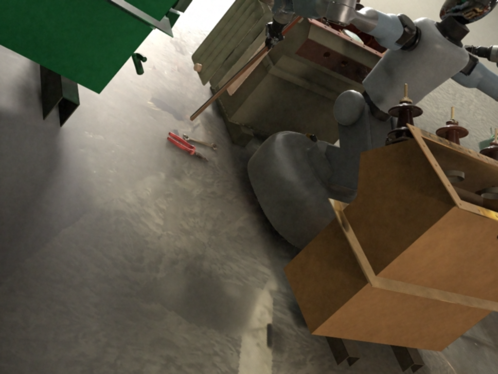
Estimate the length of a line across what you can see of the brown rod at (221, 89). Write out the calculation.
Real size ≈ 46.2 cm
Edges: (190, 119), (267, 46)
Apparent size = √((267 − 190)² + (119 − 46)²) = 106 px
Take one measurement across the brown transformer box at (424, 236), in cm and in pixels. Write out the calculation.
Real size ≈ 90.0 cm
Edges: (346, 359), (479, 151)
Apparent size = √((479 − 346)² + (359 − 151)²) = 247 px
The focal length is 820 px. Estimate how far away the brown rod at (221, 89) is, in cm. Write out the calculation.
Depth = focal length × real size ÷ apparent size = 820 × 46.2 ÷ 106 = 357.4 cm
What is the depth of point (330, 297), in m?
2.91
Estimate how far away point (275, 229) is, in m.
3.35
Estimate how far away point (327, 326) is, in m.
2.94
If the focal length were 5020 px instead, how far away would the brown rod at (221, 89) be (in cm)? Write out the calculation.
Depth = focal length × real size ÷ apparent size = 5020 × 46.2 ÷ 106 = 2188.0 cm
